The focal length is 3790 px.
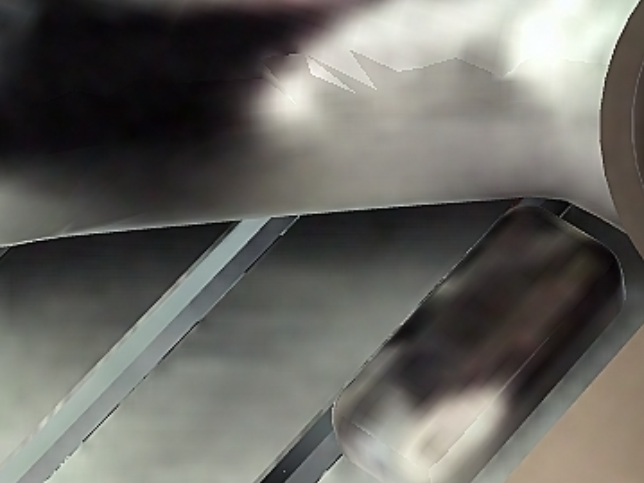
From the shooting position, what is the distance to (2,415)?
1.687 ft

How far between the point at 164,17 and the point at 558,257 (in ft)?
0.20

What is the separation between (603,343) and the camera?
0.51m

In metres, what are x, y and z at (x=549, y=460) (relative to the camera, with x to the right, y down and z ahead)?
(0.020, 0.020, 0.340)

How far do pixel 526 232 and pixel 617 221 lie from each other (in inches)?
0.50

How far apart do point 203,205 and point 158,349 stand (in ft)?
0.08

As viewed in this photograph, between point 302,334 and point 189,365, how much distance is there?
1.6 cm

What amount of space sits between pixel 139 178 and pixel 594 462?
0.575 feet

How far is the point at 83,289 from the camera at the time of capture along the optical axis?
52.4cm

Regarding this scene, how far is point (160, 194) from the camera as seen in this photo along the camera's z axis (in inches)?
20.04

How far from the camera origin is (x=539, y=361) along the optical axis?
499 millimetres

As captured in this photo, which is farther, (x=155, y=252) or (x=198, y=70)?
(x=155, y=252)

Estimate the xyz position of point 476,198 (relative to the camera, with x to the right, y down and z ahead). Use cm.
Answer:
(2.1, -0.6, 51.2)

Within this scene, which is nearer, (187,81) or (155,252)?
(187,81)

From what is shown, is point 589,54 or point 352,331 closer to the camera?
point 589,54

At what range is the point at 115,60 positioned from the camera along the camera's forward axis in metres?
0.49

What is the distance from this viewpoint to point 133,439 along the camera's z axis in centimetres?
50.9

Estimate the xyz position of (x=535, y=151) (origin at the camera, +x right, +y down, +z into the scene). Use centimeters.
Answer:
(2.8, -1.2, 49.8)

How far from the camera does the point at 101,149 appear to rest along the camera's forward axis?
0.50 m

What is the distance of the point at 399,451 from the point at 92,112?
0.06m

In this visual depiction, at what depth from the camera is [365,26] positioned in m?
0.49
